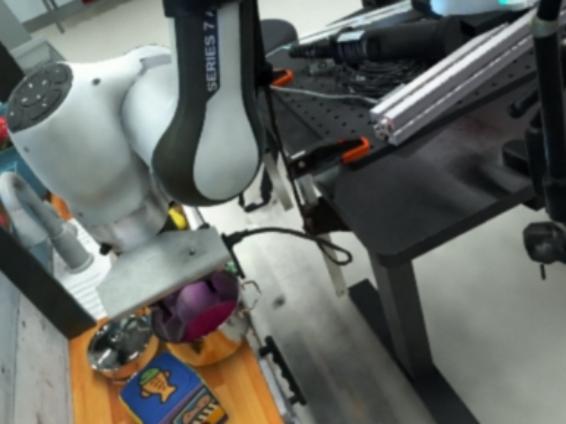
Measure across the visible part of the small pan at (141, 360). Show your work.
Actual span: about 6.9 cm
Edges: (111, 377), (156, 348)
Span in pixels = sqrt((156 - 111)^2 + (377 - 348)^2) = 54 px
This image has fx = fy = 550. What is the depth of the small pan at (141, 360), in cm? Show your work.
Distance from the camera = focal length * actual span / span in pixels = 550 * 6.9 / 54 = 70.3 cm
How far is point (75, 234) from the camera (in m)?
0.95
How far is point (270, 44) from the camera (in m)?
1.61
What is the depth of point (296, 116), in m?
0.81
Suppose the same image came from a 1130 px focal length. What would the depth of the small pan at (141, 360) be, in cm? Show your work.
Distance from the camera = focal length * actual span / span in pixels = 1130 * 6.9 / 54 = 144.4 cm
